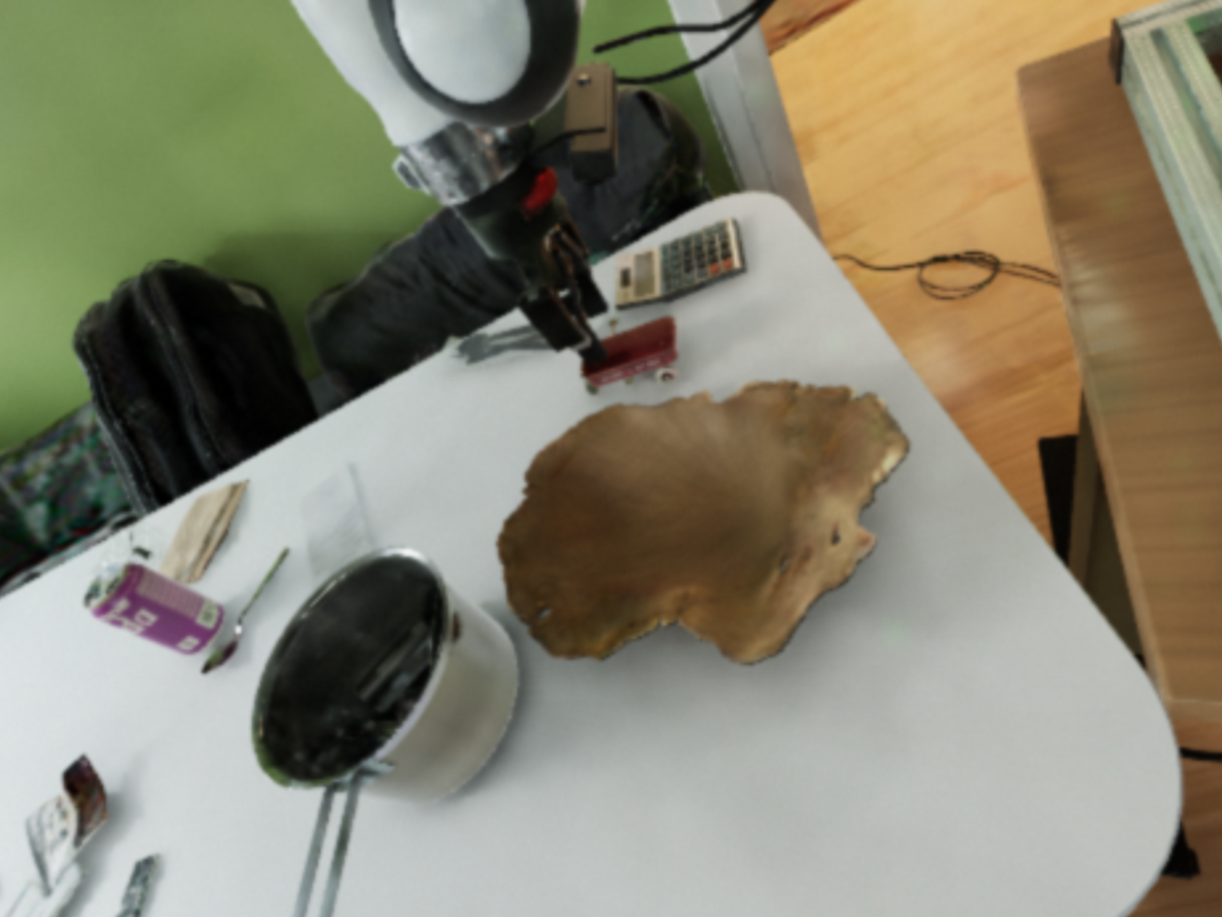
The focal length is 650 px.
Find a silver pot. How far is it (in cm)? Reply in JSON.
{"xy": [446, 730], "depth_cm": 44.1}
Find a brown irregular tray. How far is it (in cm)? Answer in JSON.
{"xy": [637, 549], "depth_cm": 52.2}
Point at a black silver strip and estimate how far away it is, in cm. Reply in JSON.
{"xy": [131, 913], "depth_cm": 56.1}
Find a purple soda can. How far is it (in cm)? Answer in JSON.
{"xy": [189, 618], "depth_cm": 72.1}
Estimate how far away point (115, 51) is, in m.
1.085
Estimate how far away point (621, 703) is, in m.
0.465
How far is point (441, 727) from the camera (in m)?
0.436
